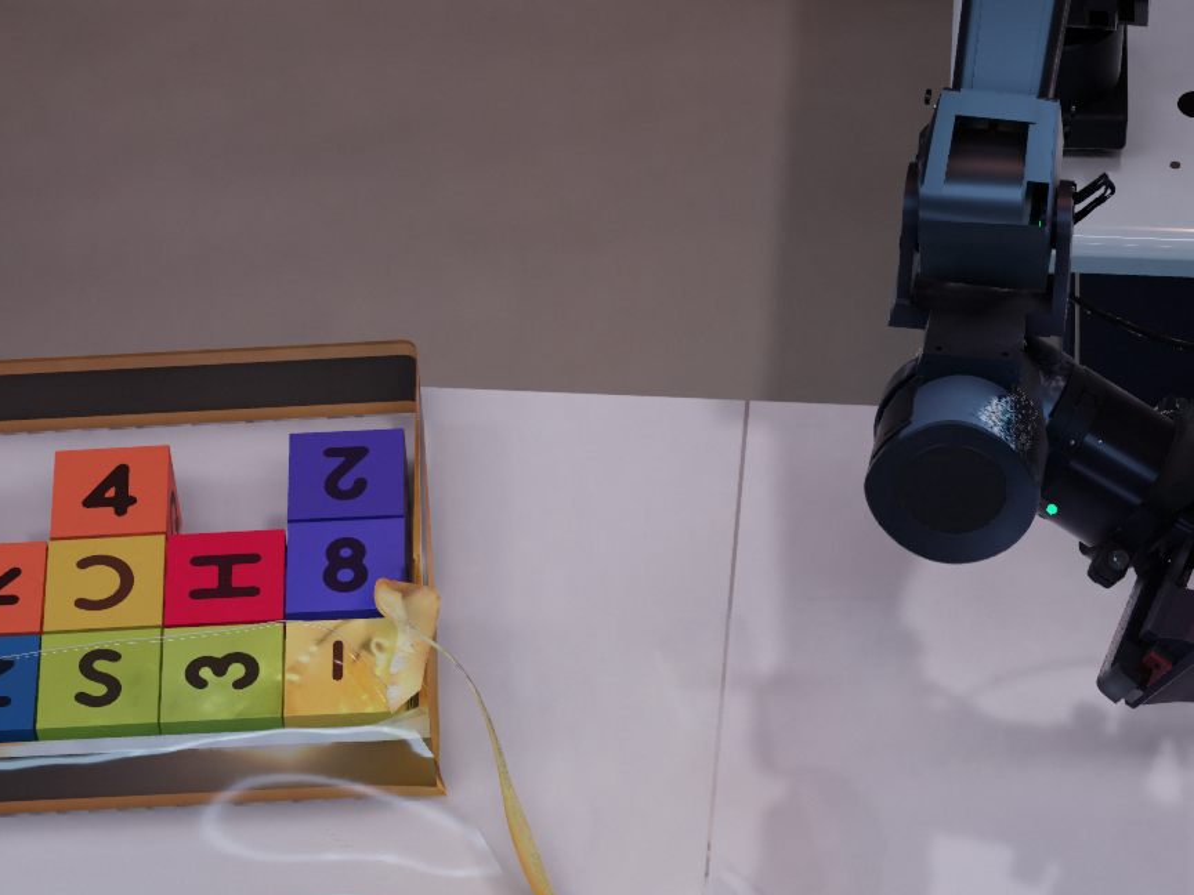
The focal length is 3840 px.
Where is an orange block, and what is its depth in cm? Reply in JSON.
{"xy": [96, 496], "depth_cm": 162.9}
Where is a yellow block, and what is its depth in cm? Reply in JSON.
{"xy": [98, 569], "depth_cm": 160.2}
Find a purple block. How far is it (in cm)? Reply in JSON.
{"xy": [318, 479], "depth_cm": 162.8}
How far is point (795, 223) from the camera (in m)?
2.841
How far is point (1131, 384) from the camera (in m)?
2.535
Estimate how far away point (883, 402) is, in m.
1.416
